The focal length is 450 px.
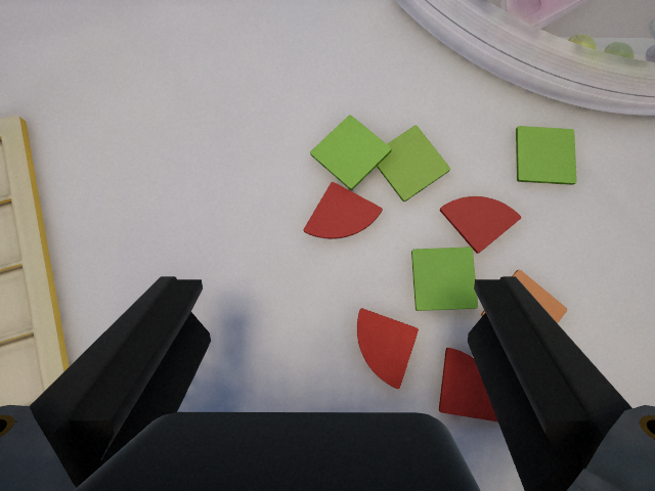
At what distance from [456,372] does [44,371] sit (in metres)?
0.17

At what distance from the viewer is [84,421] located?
0.08 m

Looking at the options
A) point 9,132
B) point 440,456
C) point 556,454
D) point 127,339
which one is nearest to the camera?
point 440,456

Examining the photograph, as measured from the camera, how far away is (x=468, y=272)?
19.0cm

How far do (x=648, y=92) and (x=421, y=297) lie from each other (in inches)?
5.12

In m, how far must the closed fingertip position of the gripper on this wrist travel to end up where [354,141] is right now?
0.08

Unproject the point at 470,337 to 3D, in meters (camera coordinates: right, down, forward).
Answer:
(0.043, 0.027, 0.133)

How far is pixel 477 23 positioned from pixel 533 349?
5.92 inches

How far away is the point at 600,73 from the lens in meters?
0.18

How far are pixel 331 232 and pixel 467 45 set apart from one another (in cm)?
10.6

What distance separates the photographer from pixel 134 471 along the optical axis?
26 millimetres

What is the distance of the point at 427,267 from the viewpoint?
0.626ft

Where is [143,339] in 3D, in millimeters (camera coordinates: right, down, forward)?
(-42, 21, 106)

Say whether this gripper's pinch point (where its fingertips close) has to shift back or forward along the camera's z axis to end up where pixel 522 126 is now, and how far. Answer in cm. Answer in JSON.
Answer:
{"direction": "forward", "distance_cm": 5.4}

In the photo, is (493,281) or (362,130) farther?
(362,130)

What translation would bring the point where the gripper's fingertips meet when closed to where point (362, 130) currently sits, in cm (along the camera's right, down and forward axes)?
(1.2, -6.5, 5.5)

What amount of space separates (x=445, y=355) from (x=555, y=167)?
0.320 feet

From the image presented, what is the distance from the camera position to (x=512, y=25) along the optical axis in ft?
0.60

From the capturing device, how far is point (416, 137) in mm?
203

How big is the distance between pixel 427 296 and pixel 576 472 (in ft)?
0.35

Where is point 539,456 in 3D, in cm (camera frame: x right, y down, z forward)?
(4.3, 4.3, 8.9)

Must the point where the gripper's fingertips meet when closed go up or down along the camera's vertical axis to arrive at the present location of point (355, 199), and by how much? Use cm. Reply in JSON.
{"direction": "up", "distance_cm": 3.4}

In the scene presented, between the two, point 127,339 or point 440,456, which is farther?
point 127,339

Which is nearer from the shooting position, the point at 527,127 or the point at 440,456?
the point at 440,456

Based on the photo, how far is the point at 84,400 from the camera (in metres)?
0.09

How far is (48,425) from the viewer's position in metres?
0.08

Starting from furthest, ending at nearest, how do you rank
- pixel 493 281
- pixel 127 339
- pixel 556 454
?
pixel 493 281 → pixel 127 339 → pixel 556 454
